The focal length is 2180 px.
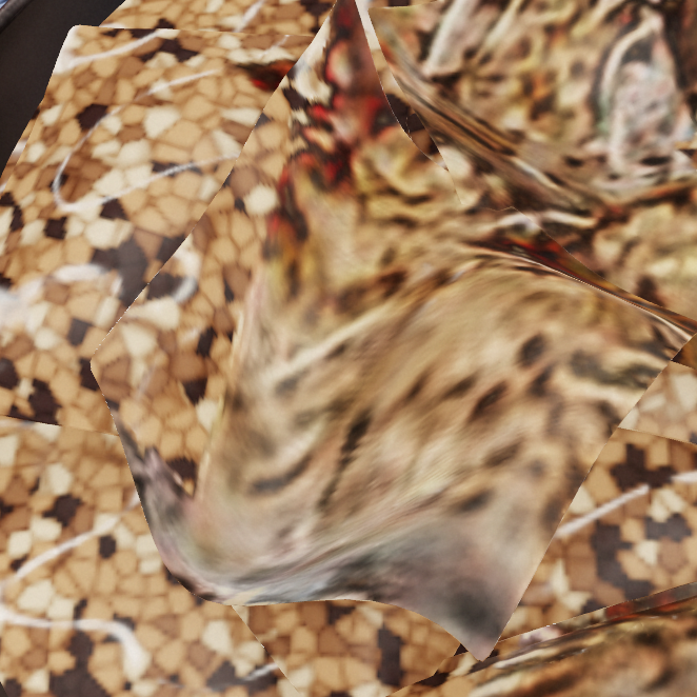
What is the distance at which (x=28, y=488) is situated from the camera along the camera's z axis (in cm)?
52.0

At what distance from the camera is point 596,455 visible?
17.23 inches

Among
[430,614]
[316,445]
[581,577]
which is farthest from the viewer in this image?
[581,577]

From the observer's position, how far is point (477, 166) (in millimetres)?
491

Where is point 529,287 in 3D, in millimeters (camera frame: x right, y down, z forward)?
(38, -13, 454)

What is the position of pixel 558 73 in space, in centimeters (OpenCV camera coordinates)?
(5.0, -6.5, 51.4)

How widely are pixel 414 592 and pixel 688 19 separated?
16.8 centimetres

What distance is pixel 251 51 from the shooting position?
0.53 m

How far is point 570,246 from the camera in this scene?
48.1cm

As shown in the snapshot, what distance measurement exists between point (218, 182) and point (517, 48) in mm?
79

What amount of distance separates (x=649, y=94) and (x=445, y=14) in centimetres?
5.3

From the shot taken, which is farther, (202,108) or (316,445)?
(202,108)

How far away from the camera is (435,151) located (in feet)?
1.75

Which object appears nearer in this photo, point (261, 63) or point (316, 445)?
point (316, 445)

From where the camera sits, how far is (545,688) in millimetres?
462

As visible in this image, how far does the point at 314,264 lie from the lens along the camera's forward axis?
47.6 centimetres

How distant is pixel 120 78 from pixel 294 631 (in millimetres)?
142
